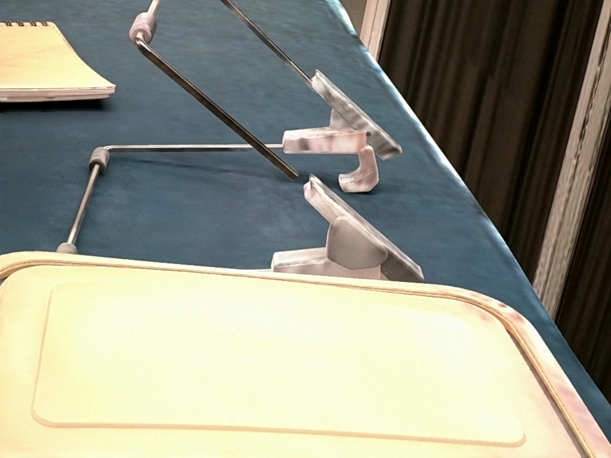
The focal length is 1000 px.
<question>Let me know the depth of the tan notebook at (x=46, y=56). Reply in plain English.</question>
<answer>Close to 656mm.</answer>
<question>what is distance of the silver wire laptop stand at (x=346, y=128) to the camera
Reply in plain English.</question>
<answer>Somewhere near 540mm.</answer>
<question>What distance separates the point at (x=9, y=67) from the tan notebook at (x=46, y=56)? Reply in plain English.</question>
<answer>My estimate is 34mm.</answer>
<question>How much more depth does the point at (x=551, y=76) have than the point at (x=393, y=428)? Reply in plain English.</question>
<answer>The point at (x=551, y=76) is farther by 904mm.</answer>
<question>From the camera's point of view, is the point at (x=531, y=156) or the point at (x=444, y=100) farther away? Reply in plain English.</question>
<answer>The more distant is the point at (x=444, y=100).</answer>
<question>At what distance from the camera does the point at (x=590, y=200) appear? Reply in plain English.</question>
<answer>It's about 1106mm away.</answer>
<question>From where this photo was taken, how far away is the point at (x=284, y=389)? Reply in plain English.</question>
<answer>264mm.</answer>
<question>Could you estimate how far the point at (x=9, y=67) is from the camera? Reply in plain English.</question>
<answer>Roughly 629mm from the viewpoint.</answer>
